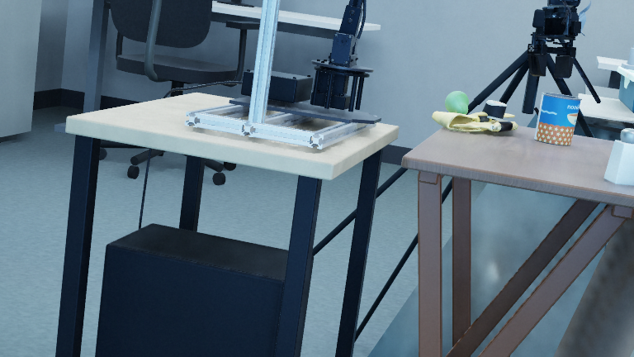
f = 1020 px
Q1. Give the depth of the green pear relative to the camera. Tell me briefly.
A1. 1.8 metres from the camera.

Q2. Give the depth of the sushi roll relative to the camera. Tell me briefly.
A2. 1.8 metres from the camera.

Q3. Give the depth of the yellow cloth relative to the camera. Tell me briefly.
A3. 1.7 metres from the camera.

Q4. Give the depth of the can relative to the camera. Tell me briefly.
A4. 1.7 metres from the camera.

